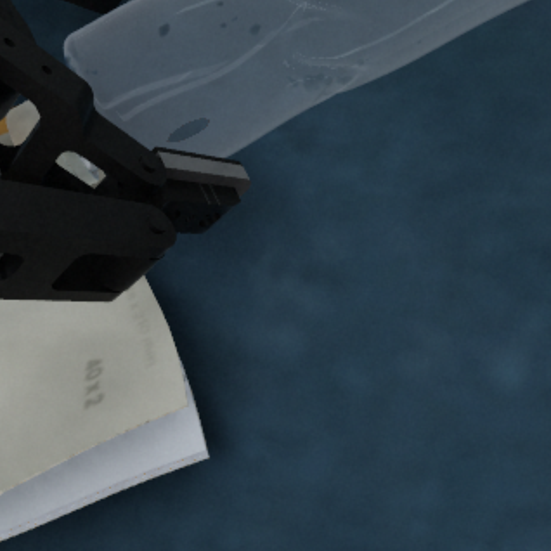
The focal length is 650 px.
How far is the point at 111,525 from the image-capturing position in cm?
20.2

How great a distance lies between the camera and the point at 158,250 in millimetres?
143

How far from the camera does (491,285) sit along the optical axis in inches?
8.41

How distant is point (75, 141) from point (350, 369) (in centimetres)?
11.2

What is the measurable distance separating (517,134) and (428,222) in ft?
0.137

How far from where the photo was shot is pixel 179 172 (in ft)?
0.552

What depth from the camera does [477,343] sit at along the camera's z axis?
0.685 ft

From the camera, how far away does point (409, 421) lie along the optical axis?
20.4cm

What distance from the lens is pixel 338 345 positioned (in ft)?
0.696

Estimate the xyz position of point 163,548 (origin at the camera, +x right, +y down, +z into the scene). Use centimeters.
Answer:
(-3.6, 8.7, 19.9)

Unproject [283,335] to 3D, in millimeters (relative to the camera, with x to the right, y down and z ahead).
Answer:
(2, 20, 215)

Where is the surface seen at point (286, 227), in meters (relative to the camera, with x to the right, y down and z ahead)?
(0.003, -0.016, 0.225)

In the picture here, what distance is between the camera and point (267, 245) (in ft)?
0.735

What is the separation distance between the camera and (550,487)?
195mm

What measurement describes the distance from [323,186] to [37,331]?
107 millimetres

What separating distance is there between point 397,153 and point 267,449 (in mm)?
109
